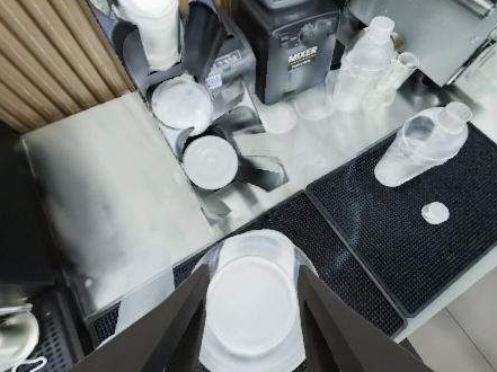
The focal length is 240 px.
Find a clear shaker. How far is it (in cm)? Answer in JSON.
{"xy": [414, 150], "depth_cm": 38.4}
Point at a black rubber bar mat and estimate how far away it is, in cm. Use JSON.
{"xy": [484, 185], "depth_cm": 51.7}
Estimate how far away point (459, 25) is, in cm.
47.9
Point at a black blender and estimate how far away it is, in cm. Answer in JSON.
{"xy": [309, 43], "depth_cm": 48.3}
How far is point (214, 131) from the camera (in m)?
0.472
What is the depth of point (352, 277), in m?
0.438
